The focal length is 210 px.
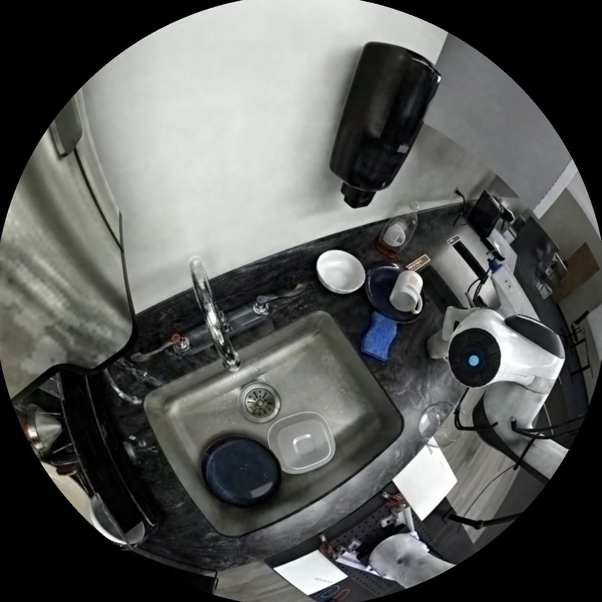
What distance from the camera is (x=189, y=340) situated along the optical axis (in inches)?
16.43

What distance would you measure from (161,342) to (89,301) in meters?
0.420

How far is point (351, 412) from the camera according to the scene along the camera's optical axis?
1.829 ft

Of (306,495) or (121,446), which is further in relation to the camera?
(306,495)

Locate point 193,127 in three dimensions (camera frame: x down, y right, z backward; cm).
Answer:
(-20.0, -12.4, -16.2)

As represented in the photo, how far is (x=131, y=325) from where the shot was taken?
0.411 feet

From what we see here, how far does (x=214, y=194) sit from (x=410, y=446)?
2.203ft

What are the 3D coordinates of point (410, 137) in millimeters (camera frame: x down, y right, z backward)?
(-229, 153, -204)

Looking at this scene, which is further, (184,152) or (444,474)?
(444,474)

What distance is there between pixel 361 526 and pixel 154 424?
63.3 centimetres

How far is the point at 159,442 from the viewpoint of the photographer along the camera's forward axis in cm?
32.3

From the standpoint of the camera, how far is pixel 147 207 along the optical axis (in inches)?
8.27

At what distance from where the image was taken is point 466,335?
18.4cm

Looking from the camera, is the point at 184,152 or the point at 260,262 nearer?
the point at 184,152

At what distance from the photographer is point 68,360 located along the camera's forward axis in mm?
76

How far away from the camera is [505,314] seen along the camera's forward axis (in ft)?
0.792

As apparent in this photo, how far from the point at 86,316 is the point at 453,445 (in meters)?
2.108
